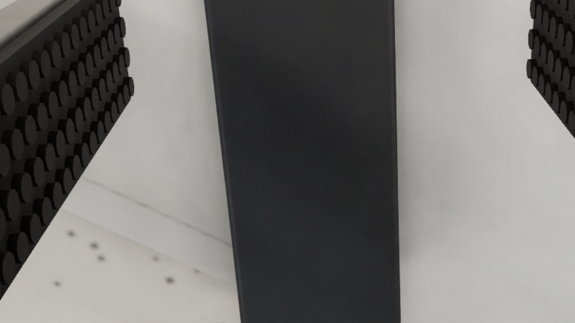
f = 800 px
[INFO] pixel (421, 272) camera depth: 198 millimeters
[INFO] pixel (153, 249) ↔ pixel (386, 306) distance: 61 millimeters
[INFO] viewer distance to the black rectangular block at pixel (287, 218): 164 millimeters
[INFO] measured depth of pixel (333, 33): 148 millimeters
[INFO] pixel (384, 190) depth (from camera): 161 millimeters
[INFO] camera-to-pixel (153, 249) distance: 198 millimeters
[INFO] pixel (386, 306) camera range: 172 millimeters
